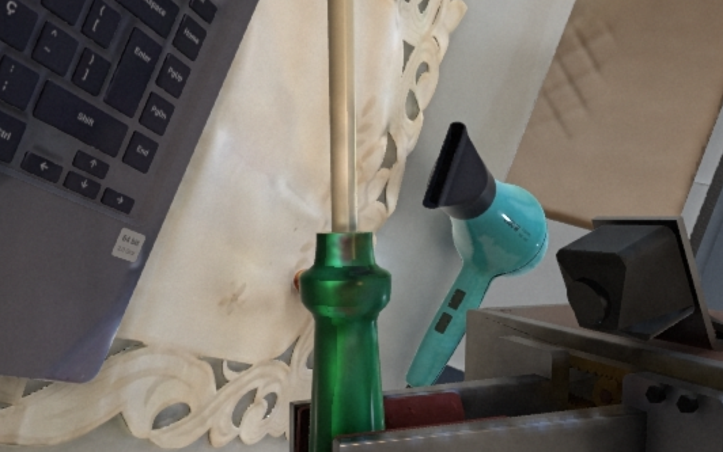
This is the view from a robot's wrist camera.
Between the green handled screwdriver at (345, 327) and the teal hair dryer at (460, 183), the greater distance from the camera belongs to the teal hair dryer.
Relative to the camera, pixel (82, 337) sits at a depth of 302 mm.
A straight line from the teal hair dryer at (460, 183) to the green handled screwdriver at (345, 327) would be 405 mm long.
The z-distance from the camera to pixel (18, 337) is 273 mm.
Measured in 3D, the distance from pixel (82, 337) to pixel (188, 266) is 82 mm.
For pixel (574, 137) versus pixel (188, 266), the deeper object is pixel (574, 137).
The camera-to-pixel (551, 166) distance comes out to 955 mm.
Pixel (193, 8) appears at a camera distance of 309 mm.
